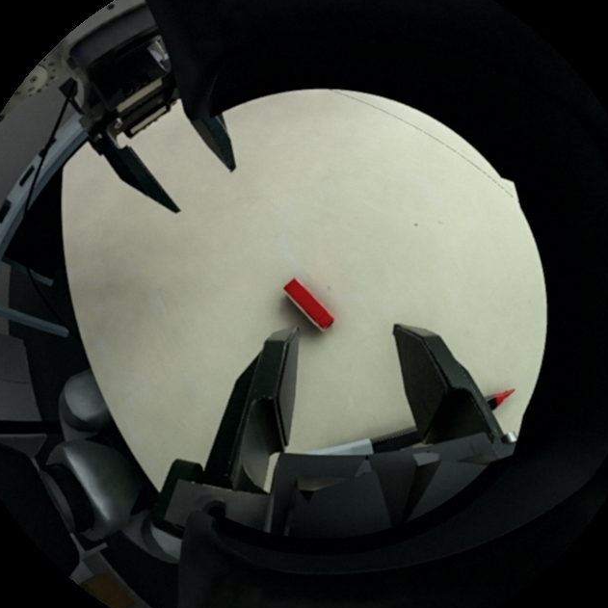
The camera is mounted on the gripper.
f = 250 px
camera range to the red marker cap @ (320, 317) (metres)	0.141
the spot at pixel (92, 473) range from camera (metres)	0.169
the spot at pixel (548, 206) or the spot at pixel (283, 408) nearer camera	spot at pixel (548, 206)
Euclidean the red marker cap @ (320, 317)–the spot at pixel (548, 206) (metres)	0.133
